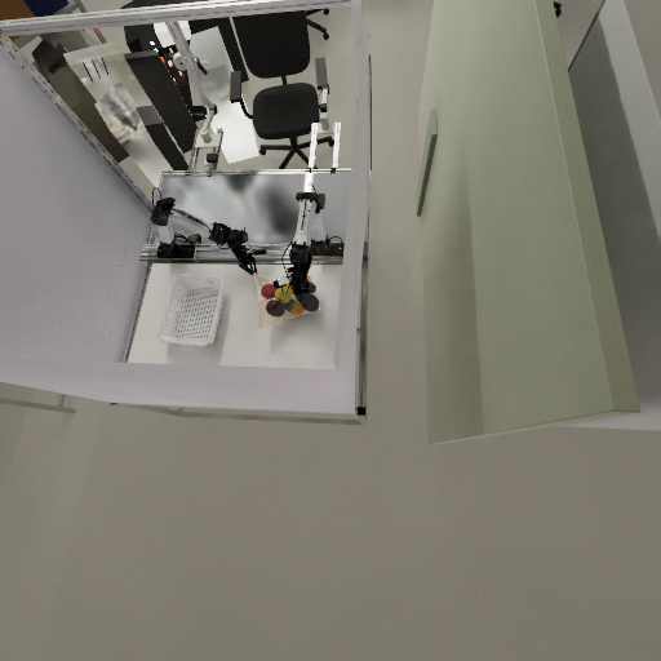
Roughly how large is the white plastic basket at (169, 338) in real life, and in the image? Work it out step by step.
Actual size: about 35.5 cm
Edges: (184, 344), (199, 275)
Size in pixels = sqrt((199 - 184)^2 + (344 - 275)^2) = 71 px
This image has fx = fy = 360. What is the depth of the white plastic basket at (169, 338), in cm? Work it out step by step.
Depth = focal length * actual size / size in pixels = 360 * 35.5 / 71 = 180.0 cm
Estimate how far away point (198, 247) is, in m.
1.94
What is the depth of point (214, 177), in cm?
210.5
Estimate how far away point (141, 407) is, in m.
1.90
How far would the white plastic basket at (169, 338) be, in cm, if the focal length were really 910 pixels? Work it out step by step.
Depth = focal length * actual size / size in pixels = 910 * 35.5 / 71 = 455.0 cm
